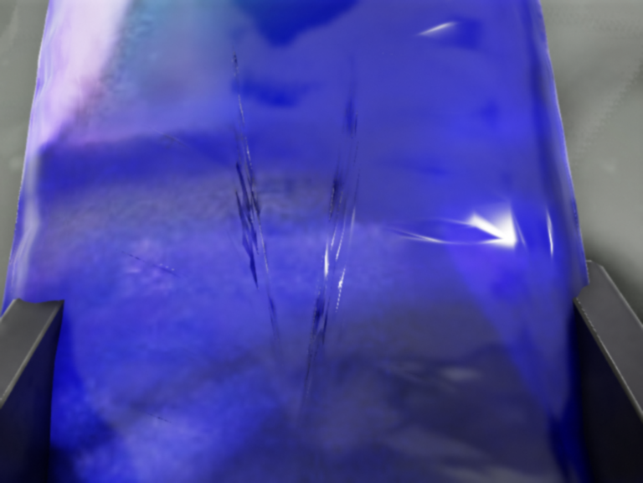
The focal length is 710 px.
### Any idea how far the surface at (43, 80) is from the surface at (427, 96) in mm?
51 mm

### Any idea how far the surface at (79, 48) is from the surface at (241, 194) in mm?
32 mm

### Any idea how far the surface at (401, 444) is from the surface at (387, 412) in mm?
4 mm

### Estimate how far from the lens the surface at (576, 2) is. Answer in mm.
137 mm

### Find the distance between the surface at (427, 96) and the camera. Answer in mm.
89 mm

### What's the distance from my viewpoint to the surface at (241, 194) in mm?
83 mm

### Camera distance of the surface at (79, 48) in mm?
93 mm

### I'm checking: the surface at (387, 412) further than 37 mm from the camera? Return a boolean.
true

